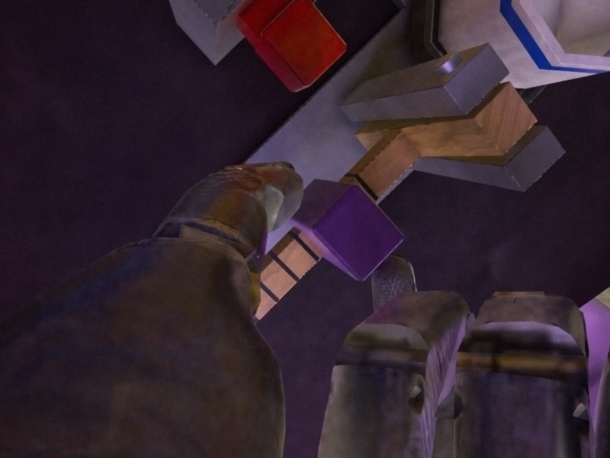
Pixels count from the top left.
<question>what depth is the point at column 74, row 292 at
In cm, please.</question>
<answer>Around 5.9 centimeters</answer>
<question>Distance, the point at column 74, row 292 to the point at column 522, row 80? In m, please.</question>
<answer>Around 0.193 meters</answer>
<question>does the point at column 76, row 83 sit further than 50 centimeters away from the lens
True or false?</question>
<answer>False</answer>
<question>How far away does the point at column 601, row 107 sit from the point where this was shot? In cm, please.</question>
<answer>Around 25.6 centimeters</answer>
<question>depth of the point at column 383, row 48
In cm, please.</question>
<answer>Around 21.7 centimeters</answer>
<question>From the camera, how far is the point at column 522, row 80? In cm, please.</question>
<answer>Around 19.4 centimeters</answer>
